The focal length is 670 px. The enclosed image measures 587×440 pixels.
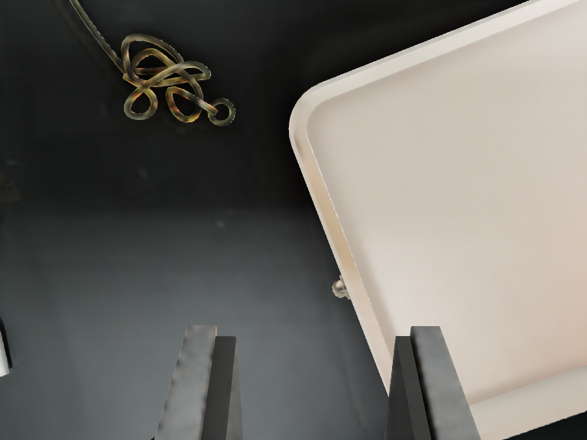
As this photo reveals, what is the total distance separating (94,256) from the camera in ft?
0.605

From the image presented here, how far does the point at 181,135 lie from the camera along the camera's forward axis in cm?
17.8

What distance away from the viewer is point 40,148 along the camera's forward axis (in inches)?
7.06

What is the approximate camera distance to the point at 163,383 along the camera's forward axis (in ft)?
0.623

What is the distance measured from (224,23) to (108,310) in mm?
84

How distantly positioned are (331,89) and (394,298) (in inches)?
2.30

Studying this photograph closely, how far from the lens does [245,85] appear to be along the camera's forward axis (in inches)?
6.91

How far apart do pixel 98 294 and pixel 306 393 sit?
0.213ft

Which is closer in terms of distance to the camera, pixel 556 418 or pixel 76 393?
pixel 556 418

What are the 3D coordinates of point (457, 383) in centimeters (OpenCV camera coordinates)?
(2.1, 2.1, 8.7)

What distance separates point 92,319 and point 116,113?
58 mm

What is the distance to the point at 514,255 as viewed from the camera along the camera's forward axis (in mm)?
173

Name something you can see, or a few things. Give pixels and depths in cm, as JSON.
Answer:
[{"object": "tangled necklace", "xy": [128, 68], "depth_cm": 17.0}]

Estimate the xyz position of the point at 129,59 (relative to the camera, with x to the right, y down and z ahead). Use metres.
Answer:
(-0.043, -0.042, 0.175)

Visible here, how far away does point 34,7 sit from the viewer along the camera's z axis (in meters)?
0.173

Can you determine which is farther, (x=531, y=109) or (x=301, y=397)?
(x=301, y=397)

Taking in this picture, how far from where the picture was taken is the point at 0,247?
184 millimetres
